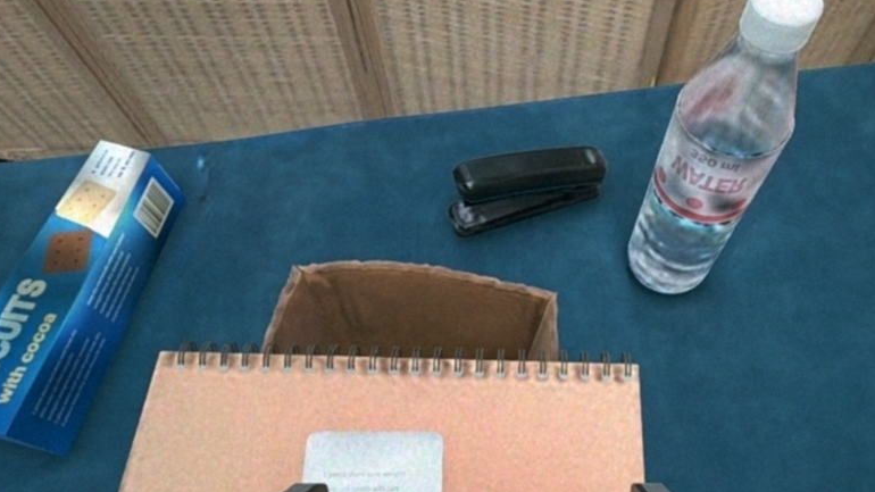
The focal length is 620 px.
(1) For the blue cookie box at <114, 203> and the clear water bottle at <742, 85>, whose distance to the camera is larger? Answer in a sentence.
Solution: The blue cookie box is farther.
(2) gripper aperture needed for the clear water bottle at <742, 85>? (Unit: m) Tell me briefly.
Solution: 0.059 m or so.
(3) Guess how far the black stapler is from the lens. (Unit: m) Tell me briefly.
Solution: 0.447 m or so.
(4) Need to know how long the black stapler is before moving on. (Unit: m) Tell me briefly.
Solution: Roughly 0.122 m at its longest.
